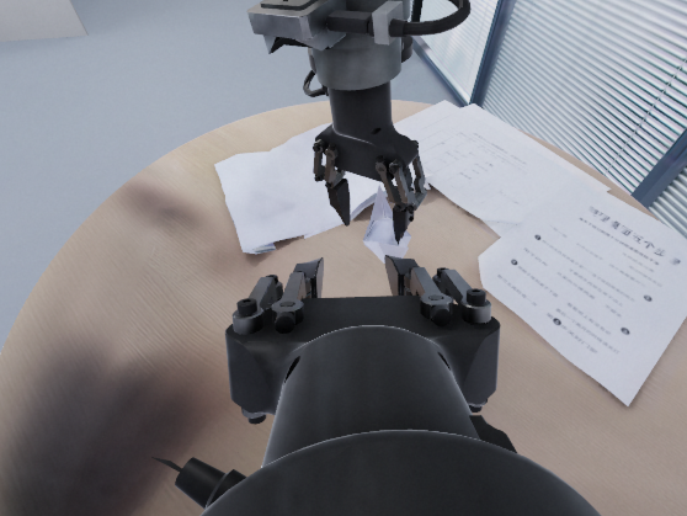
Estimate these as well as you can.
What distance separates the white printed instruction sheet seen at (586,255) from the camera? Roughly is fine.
46 cm, roughly.
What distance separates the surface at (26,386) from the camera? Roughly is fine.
38 cm, roughly.
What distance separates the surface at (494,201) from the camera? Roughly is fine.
51 cm, roughly.
